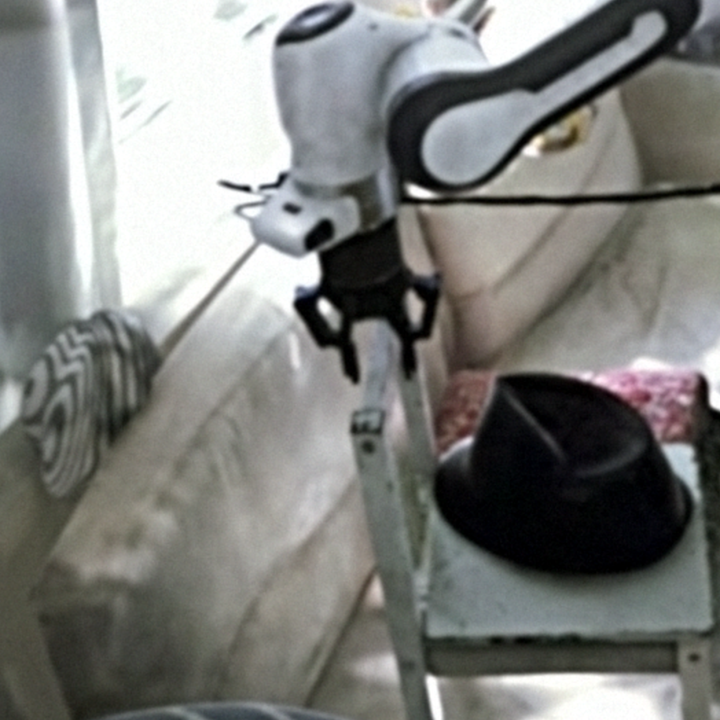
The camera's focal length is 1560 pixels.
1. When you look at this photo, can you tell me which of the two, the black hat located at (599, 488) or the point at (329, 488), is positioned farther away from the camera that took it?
The point at (329, 488)
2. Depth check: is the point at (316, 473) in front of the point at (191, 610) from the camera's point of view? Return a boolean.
False
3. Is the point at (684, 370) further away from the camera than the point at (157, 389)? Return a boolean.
True
